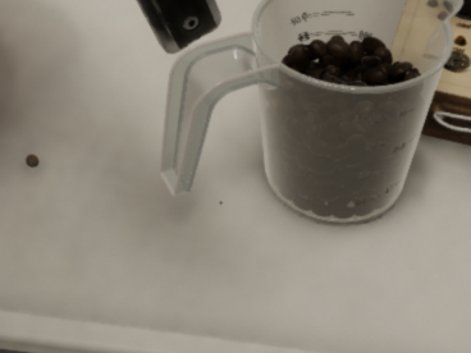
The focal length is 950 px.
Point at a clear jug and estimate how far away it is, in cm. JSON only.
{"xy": [351, 149], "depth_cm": 37.9}
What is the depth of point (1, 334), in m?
0.333
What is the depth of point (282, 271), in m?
0.393
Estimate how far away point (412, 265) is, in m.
0.400
